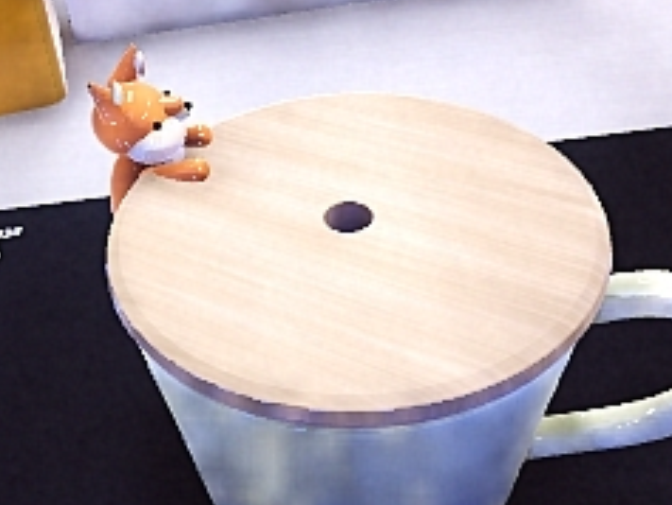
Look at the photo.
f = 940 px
What's the camera depth reading for the wooden mug lid at [418, 287]? Answer in cm. Roughly is fine. Format: JSON
=> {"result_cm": 18}
Tell me the distance from the camera to the spot at [248, 26]. Answer in cm. Roughly is fine. Format: JSON
=> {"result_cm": 44}
does the spot at [259, 171] sit closer to the lens than the spot at [645, 231] does
Format: JSON
=> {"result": true}
camera to the spot at [579, 316] longer than camera to the spot at [619, 157]? Format: JSON
=> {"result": false}
Depth of the spot at [120, 236] from the viewer? Answer in cm. Roughly is fine. Format: JSON
=> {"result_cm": 20}
Depth to the spot at [168, 265], please. Answer in cm. Roughly is fine. Format: JSON
=> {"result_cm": 19}
Find the real distance, not the image one, between the wooden mug lid at [418, 287] and the spot at [120, 236]. Answer in cm. Roughly is fine. Format: JSON
=> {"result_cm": 6}
